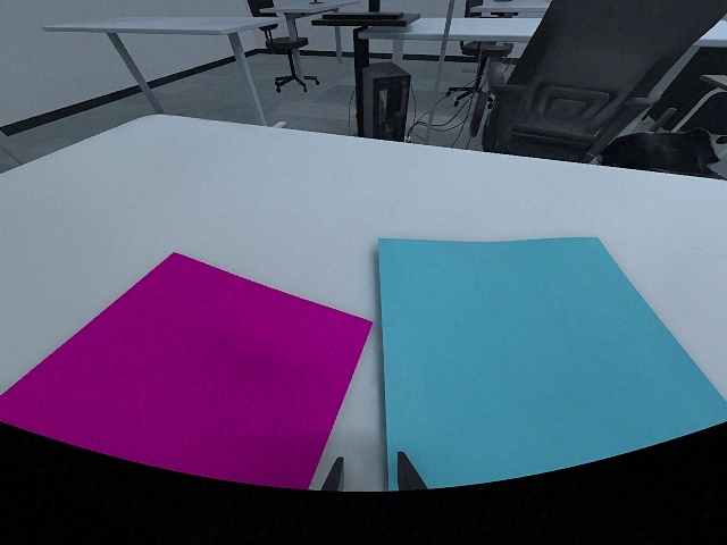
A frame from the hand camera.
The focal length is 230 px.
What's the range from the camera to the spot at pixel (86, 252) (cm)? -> 23.8cm
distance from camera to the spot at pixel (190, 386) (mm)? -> 155mm
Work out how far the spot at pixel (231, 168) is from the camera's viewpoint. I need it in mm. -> 341mm
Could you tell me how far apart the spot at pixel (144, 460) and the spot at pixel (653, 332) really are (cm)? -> 34.9cm
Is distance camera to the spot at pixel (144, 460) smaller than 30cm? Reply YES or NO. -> YES
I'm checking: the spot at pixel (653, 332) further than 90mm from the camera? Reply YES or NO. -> YES
